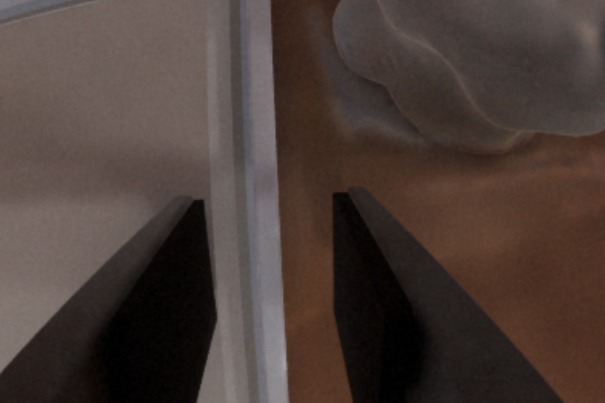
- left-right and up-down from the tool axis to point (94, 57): 4.7 centimeters left, 4.7 centimeters up
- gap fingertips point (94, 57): 7.1 centimeters
